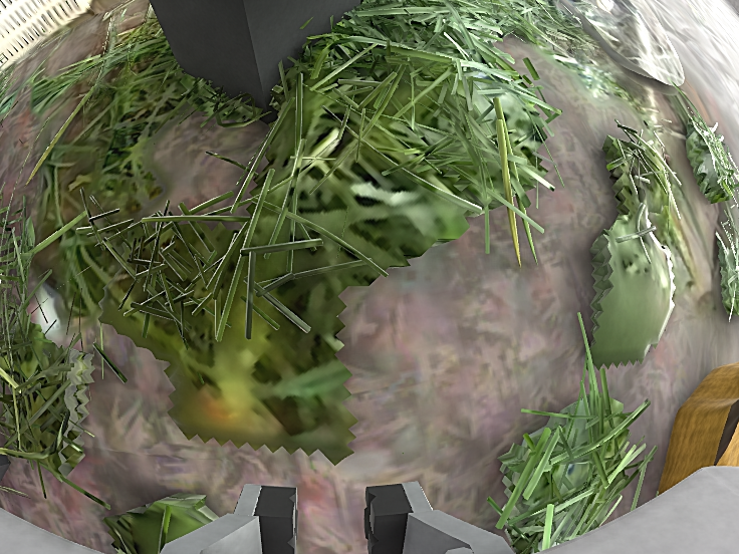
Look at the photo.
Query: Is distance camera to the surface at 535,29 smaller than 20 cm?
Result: No
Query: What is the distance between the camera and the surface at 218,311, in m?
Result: Around 0.230 m.
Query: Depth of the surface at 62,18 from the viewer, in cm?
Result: It's about 29.0 cm away.
